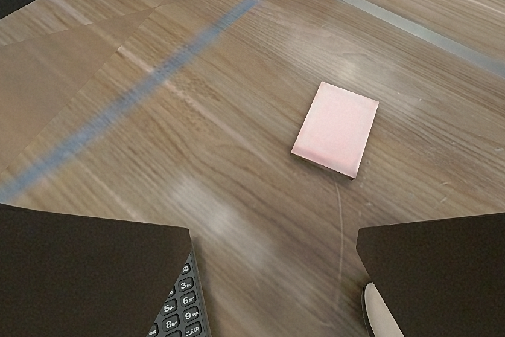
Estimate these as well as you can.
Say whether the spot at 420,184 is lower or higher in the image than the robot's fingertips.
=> higher
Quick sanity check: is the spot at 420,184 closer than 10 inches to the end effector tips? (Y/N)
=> Y
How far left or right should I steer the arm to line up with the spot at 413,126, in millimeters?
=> right by 142 millimeters
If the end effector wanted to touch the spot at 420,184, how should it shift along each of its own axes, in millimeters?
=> right by 134 millimeters; down by 21 millimeters; forward by 88 millimeters
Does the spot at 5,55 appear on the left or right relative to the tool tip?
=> left
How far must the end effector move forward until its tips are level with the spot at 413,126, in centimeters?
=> 12.4 centimeters
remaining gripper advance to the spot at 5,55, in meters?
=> 0.173 meters
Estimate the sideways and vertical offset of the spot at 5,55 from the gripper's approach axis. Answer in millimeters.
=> left by 302 millimeters; up by 96 millimeters
